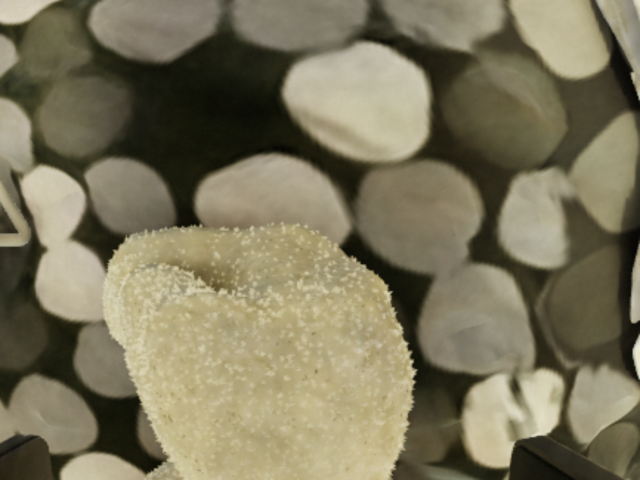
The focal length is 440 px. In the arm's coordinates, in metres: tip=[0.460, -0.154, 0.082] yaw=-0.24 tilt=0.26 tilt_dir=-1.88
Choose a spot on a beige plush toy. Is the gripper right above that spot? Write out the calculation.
Beige plush toy: pixel (246, 381)
Where the gripper would land: (281, 444)
Gap right in the picture ≈ -0.008 m
Gap up in the picture ≈ 0.013 m
Picture right, in the arm's axes = (cos(yaw), sin(yaw)) = (cos(-0.24), sin(-0.24)) = (0.971, -0.238)
Picture up, in the arm's axes = (-sin(yaw), cos(yaw)) = (0.238, 0.971)
Move = gap right × picture right + gap up × picture up = -0.008 × (0.971, -0.238) + 0.013 × (0.238, 0.971) = (-0.005, 0.015) m
New position = tip + move = (0.460, -0.154) + (-0.005, 0.015) = (0.455, -0.139) m
Distance to move = √((-0.005)² + 0.015²) = 0.016 m
Lined up (within 0.02 m)? 0.016 < 0.02, so yes
